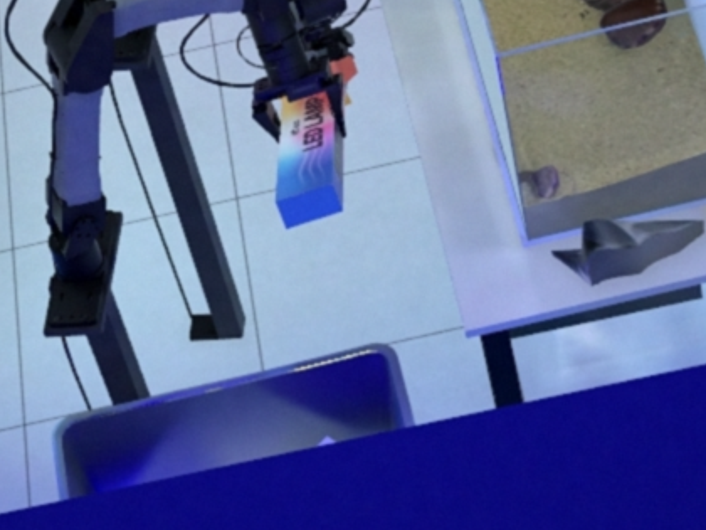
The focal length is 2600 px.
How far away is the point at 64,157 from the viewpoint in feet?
11.00

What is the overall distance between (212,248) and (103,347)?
2.029 ft

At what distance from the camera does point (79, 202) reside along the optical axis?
3.40m

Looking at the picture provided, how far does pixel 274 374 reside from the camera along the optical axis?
3.49 meters

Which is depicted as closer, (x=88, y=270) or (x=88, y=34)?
(x=88, y=34)

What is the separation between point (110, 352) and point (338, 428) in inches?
13.43

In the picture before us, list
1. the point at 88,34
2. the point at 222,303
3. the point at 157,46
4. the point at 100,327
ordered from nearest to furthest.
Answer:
the point at 88,34 < the point at 100,327 < the point at 157,46 < the point at 222,303

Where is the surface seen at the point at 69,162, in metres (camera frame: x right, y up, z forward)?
(-0.367, 0.133, 3.359)

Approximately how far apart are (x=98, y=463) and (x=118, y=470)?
31 millimetres

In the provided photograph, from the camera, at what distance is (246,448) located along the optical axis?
3.57 m

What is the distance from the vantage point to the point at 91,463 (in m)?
3.55

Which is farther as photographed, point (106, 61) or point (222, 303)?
point (222, 303)

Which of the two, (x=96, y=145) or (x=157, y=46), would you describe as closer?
(x=96, y=145)

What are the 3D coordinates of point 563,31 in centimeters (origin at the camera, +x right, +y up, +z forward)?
(29.2, 32.3, 359.3)

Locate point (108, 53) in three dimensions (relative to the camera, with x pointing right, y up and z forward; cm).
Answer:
(-30.5, 26.4, 323.3)

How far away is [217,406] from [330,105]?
0.45 meters

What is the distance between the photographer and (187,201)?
4.13 metres

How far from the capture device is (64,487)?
3.42 m

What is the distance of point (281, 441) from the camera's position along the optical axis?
11.711 ft

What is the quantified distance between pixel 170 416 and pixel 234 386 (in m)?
0.10

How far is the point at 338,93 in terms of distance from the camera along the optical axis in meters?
3.37

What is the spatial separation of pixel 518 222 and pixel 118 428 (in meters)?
0.61

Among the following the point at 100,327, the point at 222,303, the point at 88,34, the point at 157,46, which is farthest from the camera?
the point at 222,303
